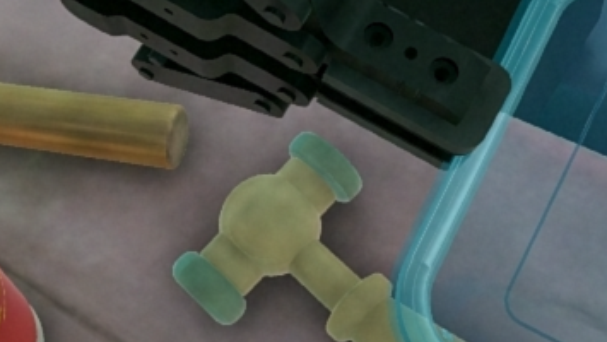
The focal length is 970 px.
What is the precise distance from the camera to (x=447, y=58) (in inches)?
8.52

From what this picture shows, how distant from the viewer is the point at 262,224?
1.102 feet

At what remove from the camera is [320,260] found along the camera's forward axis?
13.39 inches

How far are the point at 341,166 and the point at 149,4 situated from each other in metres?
0.139

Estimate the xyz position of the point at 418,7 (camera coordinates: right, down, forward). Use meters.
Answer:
(0.069, -0.100, 0.601)

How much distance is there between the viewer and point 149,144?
1.211ft

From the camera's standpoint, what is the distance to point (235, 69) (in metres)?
0.245

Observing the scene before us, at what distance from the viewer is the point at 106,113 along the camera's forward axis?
0.374m

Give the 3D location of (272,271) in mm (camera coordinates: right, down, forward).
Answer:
(-11, 35, 345)

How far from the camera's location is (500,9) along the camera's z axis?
1.811 ft

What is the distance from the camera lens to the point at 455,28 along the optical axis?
0.598m
